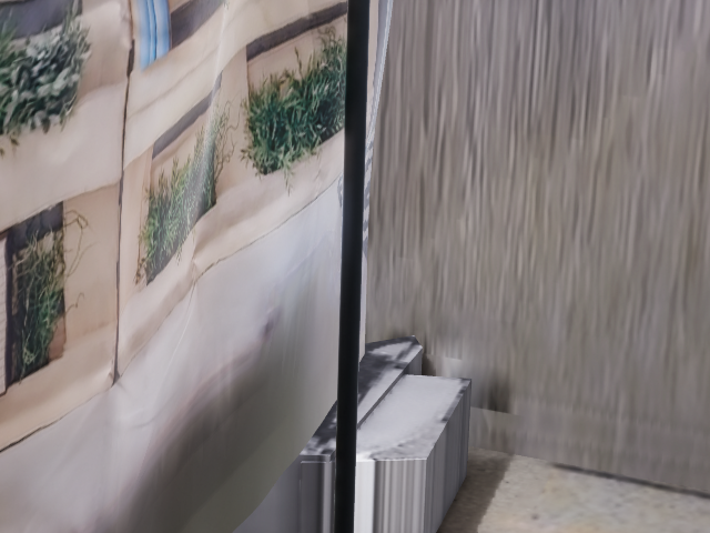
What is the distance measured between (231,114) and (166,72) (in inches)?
10.94

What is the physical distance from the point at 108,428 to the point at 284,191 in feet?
1.37

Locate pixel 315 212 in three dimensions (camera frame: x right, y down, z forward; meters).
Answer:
(-0.039, -0.053, 2.473)

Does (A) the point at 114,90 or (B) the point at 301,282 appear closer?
(A) the point at 114,90

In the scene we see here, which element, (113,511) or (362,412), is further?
(362,412)

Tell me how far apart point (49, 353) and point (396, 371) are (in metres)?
1.91

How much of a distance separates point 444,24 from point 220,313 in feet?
4.82

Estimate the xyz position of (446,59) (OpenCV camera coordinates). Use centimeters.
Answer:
(13.7, -31.0, 373.7)

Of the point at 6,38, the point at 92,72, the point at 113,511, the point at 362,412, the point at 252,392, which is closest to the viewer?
the point at 6,38

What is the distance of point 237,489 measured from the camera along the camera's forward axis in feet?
7.99

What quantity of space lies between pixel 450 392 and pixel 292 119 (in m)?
1.45

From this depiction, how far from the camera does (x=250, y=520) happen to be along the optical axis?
3640mm

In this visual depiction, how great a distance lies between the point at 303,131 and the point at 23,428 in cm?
58.1

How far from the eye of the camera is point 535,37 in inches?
144.75

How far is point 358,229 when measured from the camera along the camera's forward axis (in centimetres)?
251.9

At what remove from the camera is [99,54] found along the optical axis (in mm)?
1907

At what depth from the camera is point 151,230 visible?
2092 mm

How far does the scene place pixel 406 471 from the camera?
142.27 inches

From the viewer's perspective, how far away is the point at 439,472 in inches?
146.18

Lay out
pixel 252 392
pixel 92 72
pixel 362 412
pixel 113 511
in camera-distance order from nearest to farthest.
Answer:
pixel 92 72 → pixel 113 511 → pixel 252 392 → pixel 362 412

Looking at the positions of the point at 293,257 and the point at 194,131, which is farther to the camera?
the point at 293,257

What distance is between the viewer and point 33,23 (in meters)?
1.80

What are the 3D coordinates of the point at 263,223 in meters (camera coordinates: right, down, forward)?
(-0.087, -0.041, 2.369)
